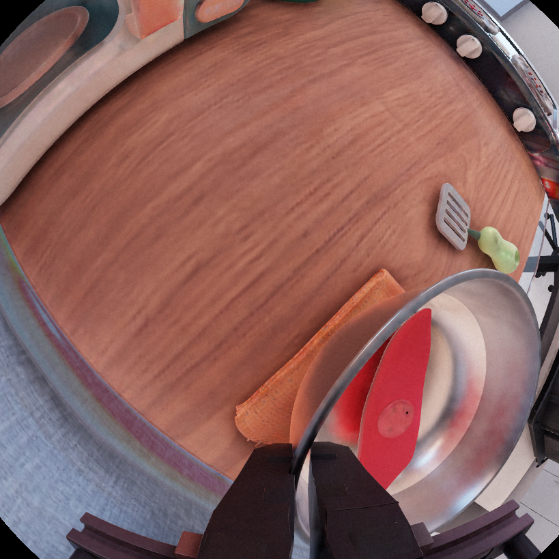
hand lateral shift for the black toy stove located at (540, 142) = 0.260 metres right.
gripper tip distance to the flat red pointed slab = 0.048 metres.
fingertip plane to the black toy stove = 0.083 metres.
the black toy stove vertical offset from gripper line, end-effector frame = 0.198 metres up.
